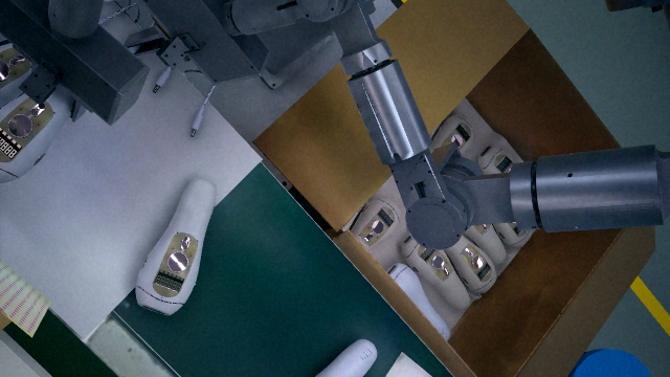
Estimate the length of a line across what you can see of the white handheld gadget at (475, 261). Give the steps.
Real size ≈ 7.0 cm
Endpoints: (459, 275), (486, 254)
Size in pixels = √((486 − 459)² + (275 − 254)²) = 34 px
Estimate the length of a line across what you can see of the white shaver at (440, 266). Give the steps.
Real size ≈ 5.9 cm
Endpoints: (428, 280), (448, 258)
Size in pixels = √((448 − 428)² + (280 − 258)²) = 30 px
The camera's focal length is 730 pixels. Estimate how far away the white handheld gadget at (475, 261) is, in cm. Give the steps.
Distance = focal length × real size / size in pixels = 730 × 7.0 / 34 = 150.3 cm
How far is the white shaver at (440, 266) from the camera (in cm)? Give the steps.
Distance = focal length × real size / size in pixels = 730 × 5.9 / 30 = 143.6 cm
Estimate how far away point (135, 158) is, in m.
1.007
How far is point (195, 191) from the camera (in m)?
1.001
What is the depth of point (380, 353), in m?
1.126
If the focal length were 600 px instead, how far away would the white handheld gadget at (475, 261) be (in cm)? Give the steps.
Distance = focal length × real size / size in pixels = 600 × 7.0 / 34 = 123.5 cm
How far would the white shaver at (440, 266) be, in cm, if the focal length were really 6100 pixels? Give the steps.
Distance = focal length × real size / size in pixels = 6100 × 5.9 / 30 = 1199.7 cm
